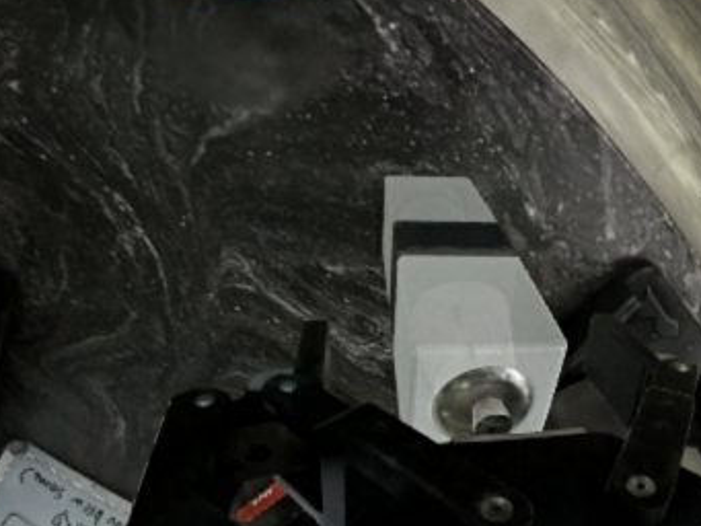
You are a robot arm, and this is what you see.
The salt mill @ [440, 298] sits 15.7 centimeters from the camera.
Between the salt mill @ [440, 298] and the point at [434, 504], the distance is 9.2 centimeters.
The point at [40, 350] lies at roughly 32.8 centimeters from the camera.
The photo places the point at [434, 514] at a depth of 7.1 centimeters.
The point at [434, 504] is at a depth of 7.0 centimeters.
distance from the point at [315, 107] to the point at [3, 27] is roughly 19.2 centimeters
The point at [89, 368] appears at a camera distance of 33.5 centimeters.
Along the camera's viewing axis, the point at [3, 27] is 22.3 centimeters out.
